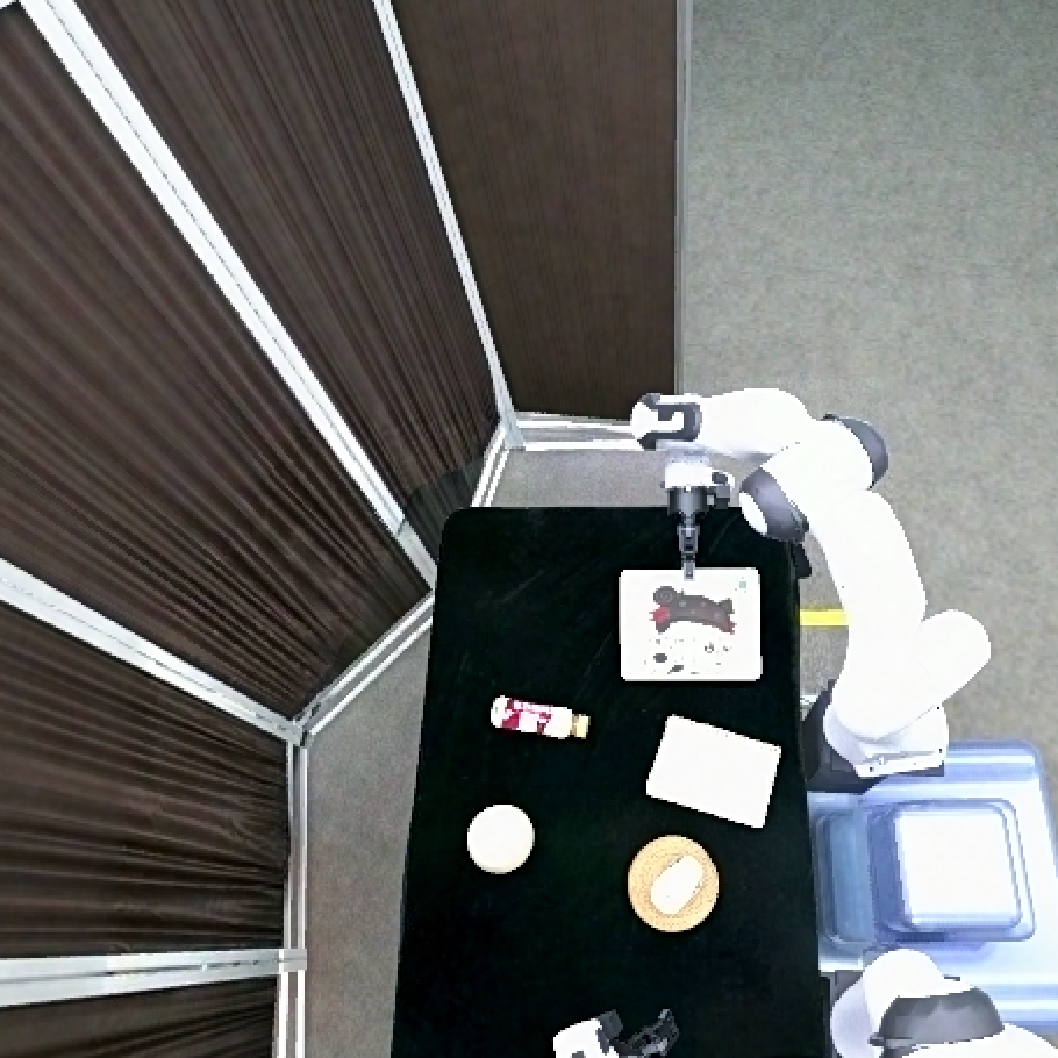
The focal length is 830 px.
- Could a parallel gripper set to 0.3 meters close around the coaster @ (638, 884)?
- Yes.
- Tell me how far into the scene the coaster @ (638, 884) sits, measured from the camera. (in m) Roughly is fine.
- Approx. 1.4 meters.
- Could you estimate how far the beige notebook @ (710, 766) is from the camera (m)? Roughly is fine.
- Approx. 1.5 meters.
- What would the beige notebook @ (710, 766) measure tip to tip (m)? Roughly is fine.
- Approx. 0.2 meters.
